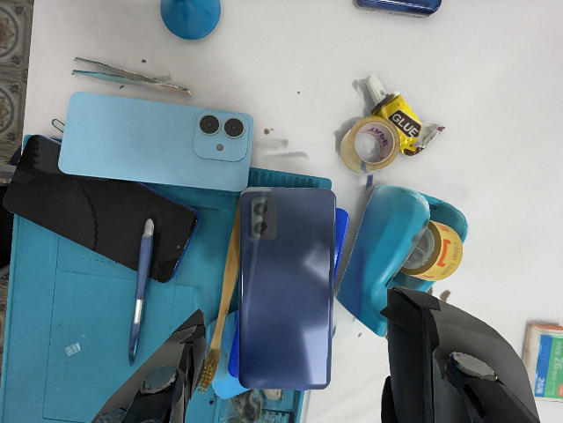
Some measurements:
<question>Need depth of the dark blue phone at (276,229) from the camera. Report lengths in cm.</question>
<answer>about 12.7 centimeters</answer>
<question>Determine whether the black screen phone at (120,221) is positioned at a distance of less than 6 centimeters from the camera.</question>
<answer>no</answer>
<question>Let me know whether the light blue back cover at (157,155) is farther from the camera than 10 centimeters.</question>
<answer>yes</answer>
<question>Which is closer: the surface at (124,334), the blue tape dispenser at (428,248)?</question>
<answer>the blue tape dispenser at (428,248)</answer>
<question>how far away is the yellow glue tube at (412,139) from the camera in this shot
Report lengths in cm.</question>
<answer>about 15.0 centimeters</answer>
<question>The metal tweezers at (158,85) is less than 30 centimeters from camera, true?</question>
<answer>yes</answer>
<question>farther from camera: the surface at (294,361) or the surface at (185,252)?</question>
<answer>the surface at (185,252)</answer>
<question>depth of the surface at (22,303)
Report lengths in cm.</question>
<answer>about 16.0 centimeters</answer>
